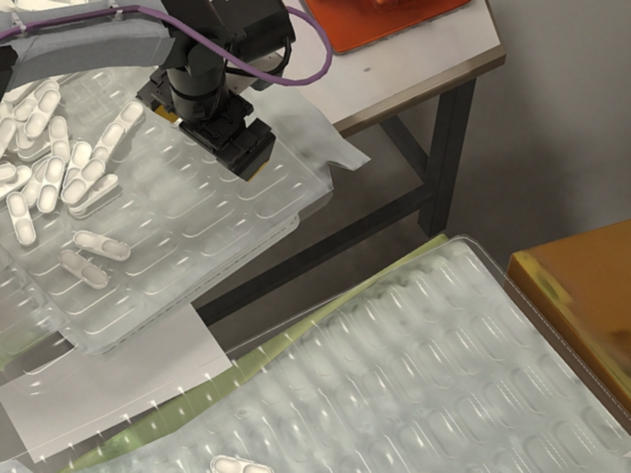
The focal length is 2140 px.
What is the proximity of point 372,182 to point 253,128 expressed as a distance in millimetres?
820

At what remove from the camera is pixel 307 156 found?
233.0cm

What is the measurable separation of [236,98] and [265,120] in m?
0.183

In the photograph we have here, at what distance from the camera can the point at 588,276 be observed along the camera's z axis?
2436mm

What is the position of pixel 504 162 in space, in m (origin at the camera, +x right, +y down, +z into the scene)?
(0.266, -0.105, 3.017)

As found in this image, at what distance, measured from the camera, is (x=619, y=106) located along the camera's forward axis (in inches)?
120.84

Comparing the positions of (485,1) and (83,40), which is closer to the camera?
(83,40)

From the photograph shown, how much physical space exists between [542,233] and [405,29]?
1.840 ft

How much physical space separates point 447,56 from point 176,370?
1.613 feet

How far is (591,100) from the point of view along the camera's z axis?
3.072m

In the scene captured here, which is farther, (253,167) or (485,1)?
(485,1)

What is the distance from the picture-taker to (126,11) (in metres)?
1.963

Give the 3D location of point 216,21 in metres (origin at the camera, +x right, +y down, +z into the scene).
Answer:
(-0.093, -0.202, 2.012)

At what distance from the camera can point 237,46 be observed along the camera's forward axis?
6.845 ft

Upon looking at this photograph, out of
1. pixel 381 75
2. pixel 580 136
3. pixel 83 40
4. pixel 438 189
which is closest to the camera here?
pixel 83 40

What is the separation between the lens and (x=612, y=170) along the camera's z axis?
118.85 inches

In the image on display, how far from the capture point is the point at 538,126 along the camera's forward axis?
10.000 ft

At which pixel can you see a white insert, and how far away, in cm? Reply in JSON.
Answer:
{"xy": [85, 183], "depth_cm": 227.3}
